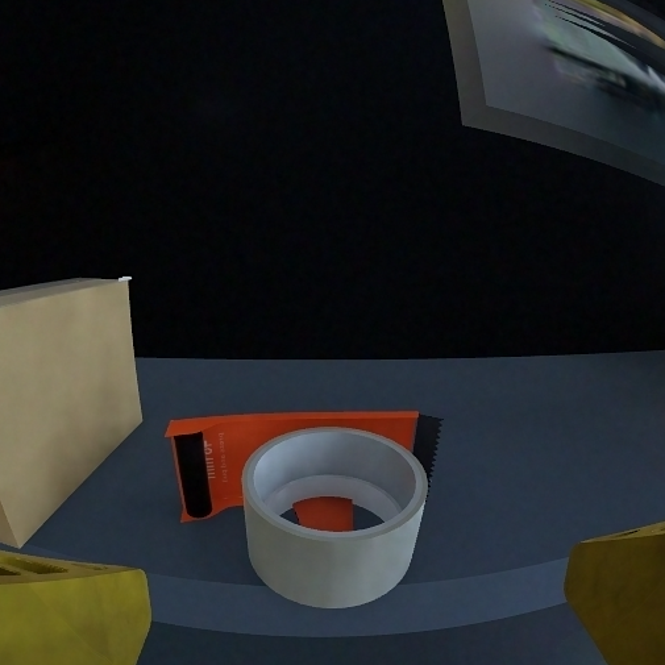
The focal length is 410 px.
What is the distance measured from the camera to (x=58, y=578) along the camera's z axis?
4.0 cm

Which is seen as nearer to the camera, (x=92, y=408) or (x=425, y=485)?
(x=425, y=485)

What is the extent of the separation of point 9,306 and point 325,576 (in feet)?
0.661

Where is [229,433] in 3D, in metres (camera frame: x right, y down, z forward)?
(-0.057, 0.057, 0.220)

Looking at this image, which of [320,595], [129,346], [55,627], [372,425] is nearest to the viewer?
[55,627]

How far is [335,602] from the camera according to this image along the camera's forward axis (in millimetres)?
151

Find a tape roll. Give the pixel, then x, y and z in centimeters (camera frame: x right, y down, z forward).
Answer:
(306, 477), at (-1.4, 8.2, 22.1)

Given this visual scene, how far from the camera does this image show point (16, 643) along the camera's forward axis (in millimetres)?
28

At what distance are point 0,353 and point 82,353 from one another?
83 millimetres

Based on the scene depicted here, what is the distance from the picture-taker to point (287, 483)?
0.704ft

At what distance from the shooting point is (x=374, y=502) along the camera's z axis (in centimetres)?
21.6

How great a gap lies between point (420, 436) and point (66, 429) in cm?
21.9

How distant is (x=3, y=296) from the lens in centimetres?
18.7

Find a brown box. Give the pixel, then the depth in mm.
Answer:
(57, 410), 209 mm

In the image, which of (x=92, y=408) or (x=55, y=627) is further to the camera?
(x=92, y=408)

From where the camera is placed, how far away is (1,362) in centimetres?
15.9

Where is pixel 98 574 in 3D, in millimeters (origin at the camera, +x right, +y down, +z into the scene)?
(-37, 40, 50)

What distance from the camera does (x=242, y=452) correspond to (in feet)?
0.737

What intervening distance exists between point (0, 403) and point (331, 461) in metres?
0.183
